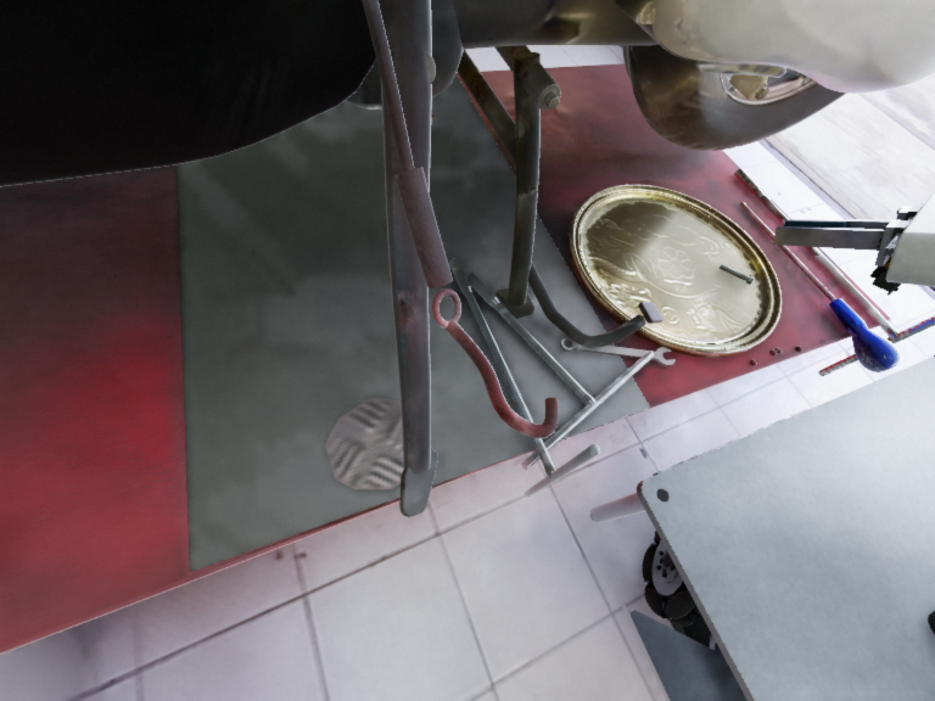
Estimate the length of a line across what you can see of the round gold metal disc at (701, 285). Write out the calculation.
Actual size ≈ 26.8 cm
Edge pixels: (571, 220), (777, 323)
Apparent size = √((777 - 571)² + (323 - 220)²) = 230 px
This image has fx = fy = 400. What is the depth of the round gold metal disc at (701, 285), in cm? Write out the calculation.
Depth = focal length · actual size / apparent size = 400 · 26.8 / 230 = 46.6 cm
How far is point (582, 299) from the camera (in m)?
0.448
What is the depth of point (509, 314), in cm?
41.1
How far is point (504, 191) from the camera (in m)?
0.521
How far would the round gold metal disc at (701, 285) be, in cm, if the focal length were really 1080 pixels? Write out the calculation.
Depth = focal length · actual size / apparent size = 1080 · 26.8 / 230 = 125.8 cm
